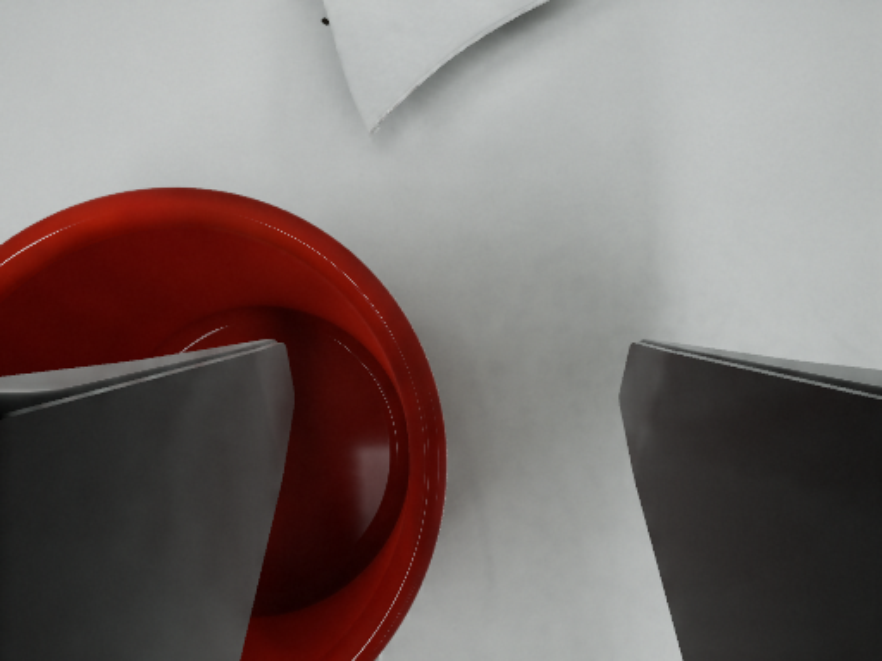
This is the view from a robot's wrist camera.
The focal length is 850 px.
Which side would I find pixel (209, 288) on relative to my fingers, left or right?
left

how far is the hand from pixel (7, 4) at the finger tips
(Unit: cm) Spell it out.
nineteen centimetres

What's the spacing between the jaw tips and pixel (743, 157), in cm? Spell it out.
fifteen centimetres

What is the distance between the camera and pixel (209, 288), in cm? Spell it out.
nineteen centimetres

